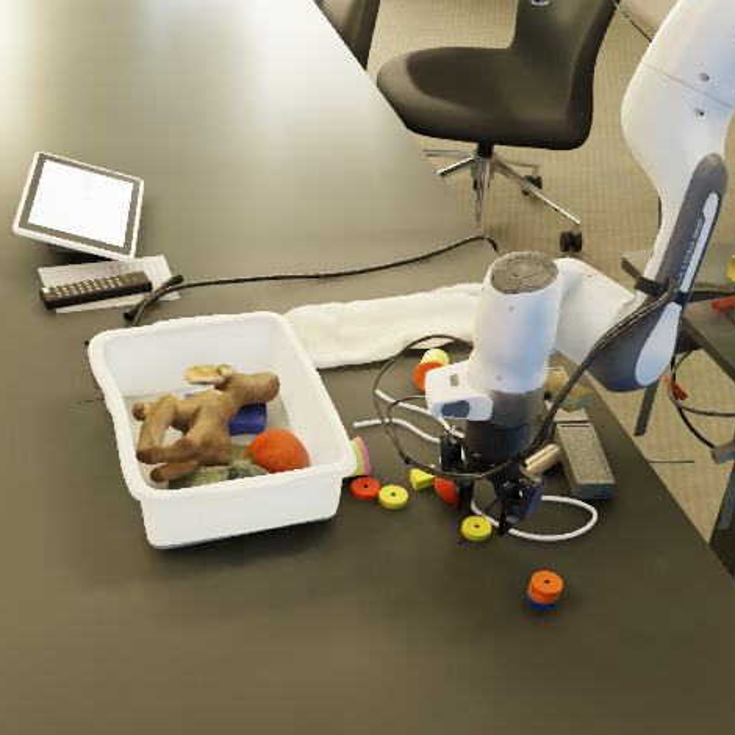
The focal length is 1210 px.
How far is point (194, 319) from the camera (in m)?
1.635
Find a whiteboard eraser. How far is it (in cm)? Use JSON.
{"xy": [577, 457], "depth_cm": 157.1}
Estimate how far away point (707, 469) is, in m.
2.791
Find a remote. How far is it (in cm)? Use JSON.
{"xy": [136, 280], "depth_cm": 184.7}
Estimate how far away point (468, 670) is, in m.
1.312
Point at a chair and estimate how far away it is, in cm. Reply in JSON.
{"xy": [491, 114], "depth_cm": 314.4}
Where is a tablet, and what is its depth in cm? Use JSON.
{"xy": [66, 197], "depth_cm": 194.2}
